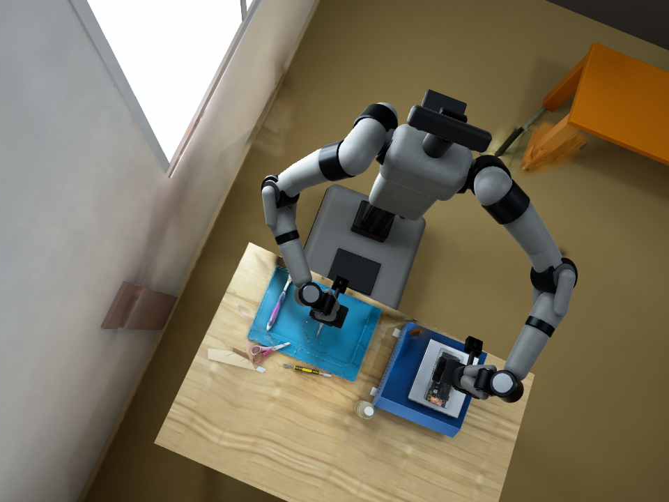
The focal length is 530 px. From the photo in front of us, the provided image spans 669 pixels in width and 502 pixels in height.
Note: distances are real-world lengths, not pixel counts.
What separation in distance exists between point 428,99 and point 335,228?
3.410 ft

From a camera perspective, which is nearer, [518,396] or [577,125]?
[518,396]

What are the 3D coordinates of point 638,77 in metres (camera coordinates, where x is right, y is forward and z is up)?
(1.336, 2.353, 0.761)

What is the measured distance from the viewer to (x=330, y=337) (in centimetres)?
163.9

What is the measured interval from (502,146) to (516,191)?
1.654 m

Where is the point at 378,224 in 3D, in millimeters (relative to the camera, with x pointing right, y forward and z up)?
(180, 2166, 107)

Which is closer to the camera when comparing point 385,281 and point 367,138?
point 367,138

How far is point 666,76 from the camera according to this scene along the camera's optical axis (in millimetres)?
2370

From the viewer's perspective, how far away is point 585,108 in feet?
7.510

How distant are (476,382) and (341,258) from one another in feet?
3.583

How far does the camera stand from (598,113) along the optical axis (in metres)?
2.291

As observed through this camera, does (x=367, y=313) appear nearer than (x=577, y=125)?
Yes

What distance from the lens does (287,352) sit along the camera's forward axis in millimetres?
1615

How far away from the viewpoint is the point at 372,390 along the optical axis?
63.69 inches

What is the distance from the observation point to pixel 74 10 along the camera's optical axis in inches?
34.87

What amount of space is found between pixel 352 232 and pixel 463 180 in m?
1.113

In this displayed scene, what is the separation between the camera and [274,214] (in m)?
1.370
